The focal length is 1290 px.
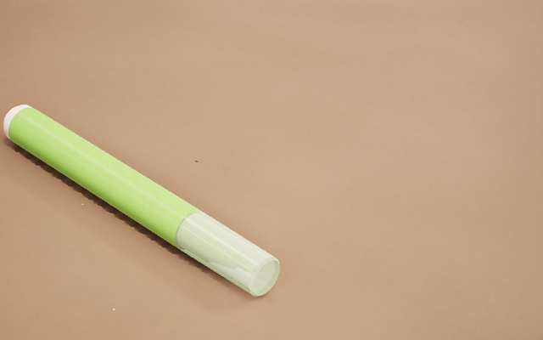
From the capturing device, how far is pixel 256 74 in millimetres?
561

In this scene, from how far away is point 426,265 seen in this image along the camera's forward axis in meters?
0.448

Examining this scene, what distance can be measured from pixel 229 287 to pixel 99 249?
47 mm

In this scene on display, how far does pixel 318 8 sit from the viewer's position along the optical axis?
2.075ft

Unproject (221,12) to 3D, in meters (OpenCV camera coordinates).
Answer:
(-0.024, -0.075, 0.614)

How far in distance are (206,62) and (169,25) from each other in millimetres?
39

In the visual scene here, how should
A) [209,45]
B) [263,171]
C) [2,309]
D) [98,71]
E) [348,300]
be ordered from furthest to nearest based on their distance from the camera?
[209,45] > [98,71] > [263,171] > [348,300] > [2,309]

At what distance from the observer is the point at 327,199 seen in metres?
0.478

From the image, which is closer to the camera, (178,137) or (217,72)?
(178,137)

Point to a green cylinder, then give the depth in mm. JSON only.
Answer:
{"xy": [48, 141], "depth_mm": 465}

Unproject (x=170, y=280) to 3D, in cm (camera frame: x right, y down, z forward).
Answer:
(-3.3, 3.6, 42.2)

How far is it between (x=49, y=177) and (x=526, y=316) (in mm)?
176

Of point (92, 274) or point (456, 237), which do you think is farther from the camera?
point (456, 237)

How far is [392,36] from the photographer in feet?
2.015

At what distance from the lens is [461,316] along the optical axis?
424mm

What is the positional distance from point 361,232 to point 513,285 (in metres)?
0.057

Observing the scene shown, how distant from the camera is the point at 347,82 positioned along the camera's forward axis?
0.565 m

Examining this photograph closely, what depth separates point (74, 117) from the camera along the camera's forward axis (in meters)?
0.509
